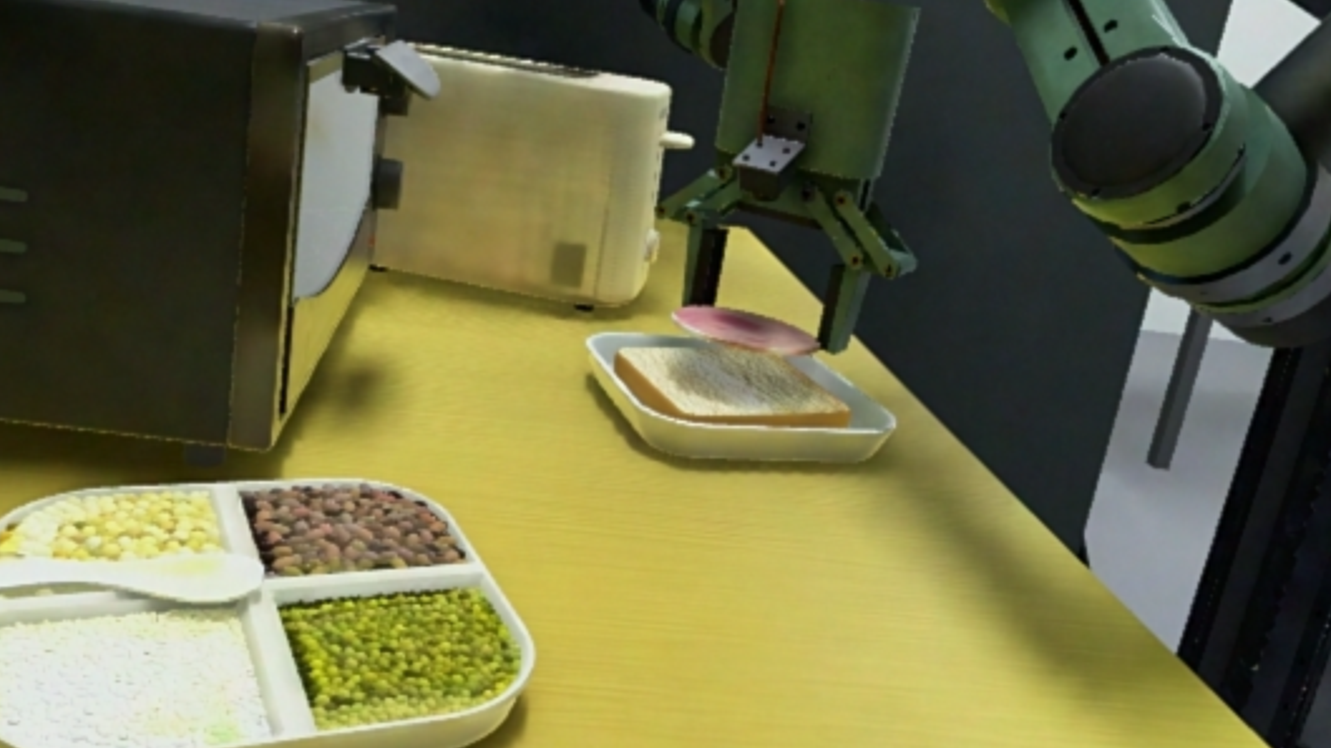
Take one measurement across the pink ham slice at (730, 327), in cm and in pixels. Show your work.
Physical span ≈ 8.5 cm
Edge pixels: (671, 316), (819, 345)
Span in the image = √((819 − 671)² + (345 − 316)²) = 151 px
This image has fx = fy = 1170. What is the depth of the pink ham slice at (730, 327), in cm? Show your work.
Depth = focal length × physical span ÷ span in the image = 1170 × 8.5 ÷ 151 = 65.9 cm
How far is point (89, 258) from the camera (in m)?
0.47
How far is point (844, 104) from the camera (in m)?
0.62
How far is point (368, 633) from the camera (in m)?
0.38
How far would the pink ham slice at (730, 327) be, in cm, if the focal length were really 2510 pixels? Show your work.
Depth = focal length × physical span ÷ span in the image = 2510 × 8.5 ÷ 151 = 141.3 cm
